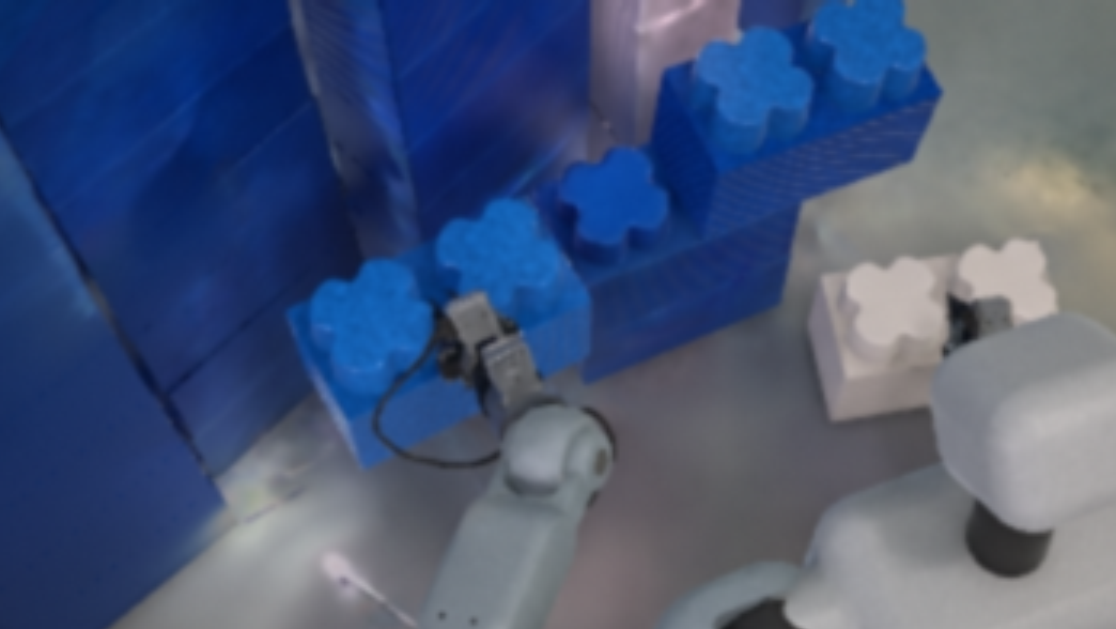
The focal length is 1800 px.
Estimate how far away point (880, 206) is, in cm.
256.0
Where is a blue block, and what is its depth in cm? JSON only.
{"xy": [800, 113], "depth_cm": 202.1}
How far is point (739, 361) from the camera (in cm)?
246.6
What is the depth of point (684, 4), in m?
2.11
